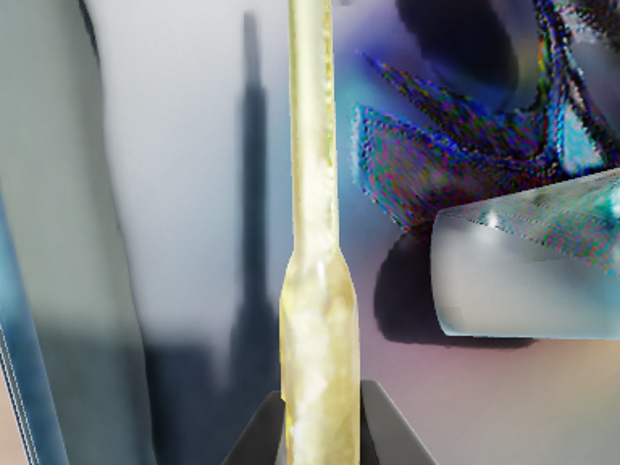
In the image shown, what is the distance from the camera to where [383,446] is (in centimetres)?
8.2

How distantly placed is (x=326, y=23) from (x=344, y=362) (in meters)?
0.049

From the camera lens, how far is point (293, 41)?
0.089 m

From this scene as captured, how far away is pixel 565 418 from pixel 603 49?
99mm

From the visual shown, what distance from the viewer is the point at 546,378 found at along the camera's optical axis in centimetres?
17.1

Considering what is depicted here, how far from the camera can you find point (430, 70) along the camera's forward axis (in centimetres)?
14.1

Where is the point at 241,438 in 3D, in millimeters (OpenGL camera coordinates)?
(-9, -28, -91)

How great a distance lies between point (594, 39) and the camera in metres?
0.136

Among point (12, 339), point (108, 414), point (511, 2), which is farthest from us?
point (108, 414)

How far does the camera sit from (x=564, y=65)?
13.8 centimetres

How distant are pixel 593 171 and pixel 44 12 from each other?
12.0 centimetres

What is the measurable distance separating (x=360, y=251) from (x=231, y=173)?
0.037 meters

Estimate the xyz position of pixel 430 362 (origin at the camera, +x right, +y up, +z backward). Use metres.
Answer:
(0.032, -0.034, -0.172)

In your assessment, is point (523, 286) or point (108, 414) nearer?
point (523, 286)

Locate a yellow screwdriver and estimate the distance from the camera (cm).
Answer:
(315,391), 9.8 cm

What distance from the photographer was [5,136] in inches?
4.37

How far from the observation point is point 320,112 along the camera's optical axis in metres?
0.090

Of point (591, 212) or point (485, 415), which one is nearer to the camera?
point (591, 212)
